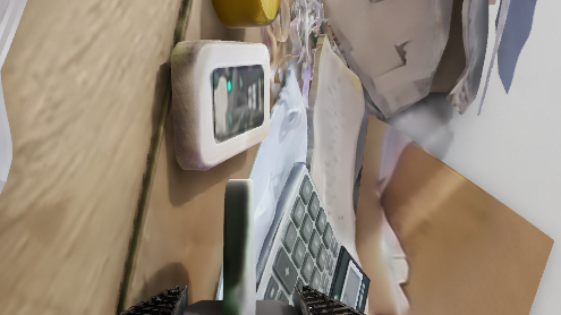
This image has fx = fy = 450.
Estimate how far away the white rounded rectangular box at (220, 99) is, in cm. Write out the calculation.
True span ≈ 6.1 cm
Edges: (220, 40), (220, 162)
Span in the image = 162 - 40 = 122 px
Depth = focal length · true span / span in the image = 450 · 6.1 / 122 = 22.5 cm
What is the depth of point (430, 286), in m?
0.514
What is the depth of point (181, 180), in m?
0.227
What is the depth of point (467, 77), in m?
0.535
